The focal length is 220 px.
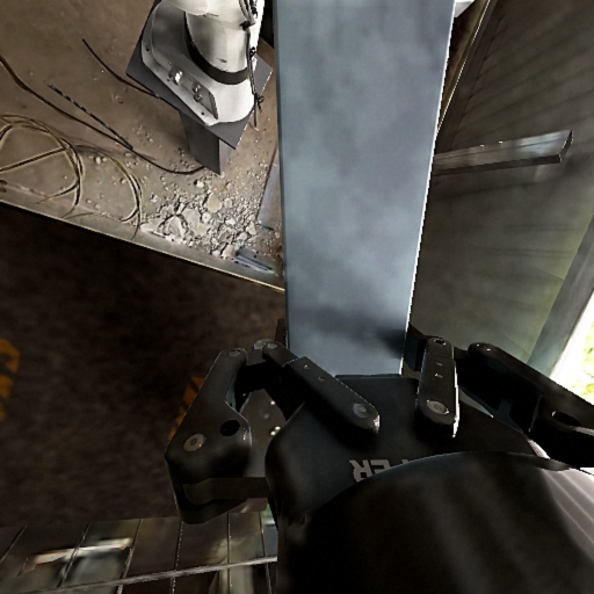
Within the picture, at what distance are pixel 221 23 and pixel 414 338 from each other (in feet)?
1.461

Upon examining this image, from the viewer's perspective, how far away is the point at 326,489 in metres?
0.055

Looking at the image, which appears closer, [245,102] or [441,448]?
[441,448]

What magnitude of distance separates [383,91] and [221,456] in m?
0.154

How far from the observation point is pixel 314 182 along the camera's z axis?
11.1 centimetres

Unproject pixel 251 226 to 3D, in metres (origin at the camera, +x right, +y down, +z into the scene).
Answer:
(-0.225, -0.344, 1.094)

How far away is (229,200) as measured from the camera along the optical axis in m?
1.033

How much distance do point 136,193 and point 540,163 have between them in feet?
4.710

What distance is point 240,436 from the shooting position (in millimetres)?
67

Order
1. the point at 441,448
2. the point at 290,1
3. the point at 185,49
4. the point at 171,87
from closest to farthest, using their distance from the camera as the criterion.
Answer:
the point at 441,448 < the point at 290,1 < the point at 185,49 < the point at 171,87

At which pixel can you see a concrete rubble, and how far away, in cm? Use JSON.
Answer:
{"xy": [183, 229], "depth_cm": 99.9}

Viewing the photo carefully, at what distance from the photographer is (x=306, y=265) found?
0.407ft

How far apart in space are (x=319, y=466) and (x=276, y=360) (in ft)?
0.162

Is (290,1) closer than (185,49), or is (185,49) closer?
(290,1)

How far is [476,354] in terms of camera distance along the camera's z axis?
0.110 metres

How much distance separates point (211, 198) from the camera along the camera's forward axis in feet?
3.292

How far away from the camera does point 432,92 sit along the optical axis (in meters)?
0.100

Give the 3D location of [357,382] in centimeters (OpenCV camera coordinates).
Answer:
(2.5, 3.6, 9.3)
